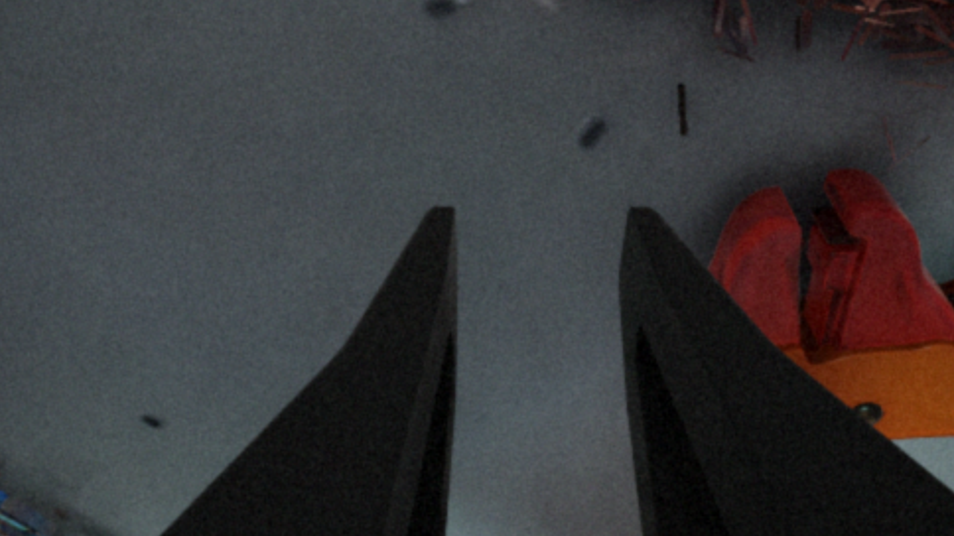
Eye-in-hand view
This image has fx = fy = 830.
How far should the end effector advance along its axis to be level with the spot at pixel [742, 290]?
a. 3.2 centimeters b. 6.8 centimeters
a. 3.2 centimeters
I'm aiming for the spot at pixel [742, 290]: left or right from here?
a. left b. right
b. right
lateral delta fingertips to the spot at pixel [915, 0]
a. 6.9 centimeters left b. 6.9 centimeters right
b. 6.9 centimeters right
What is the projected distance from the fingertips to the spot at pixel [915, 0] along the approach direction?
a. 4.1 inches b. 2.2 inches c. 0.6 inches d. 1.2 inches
b. 2.2 inches
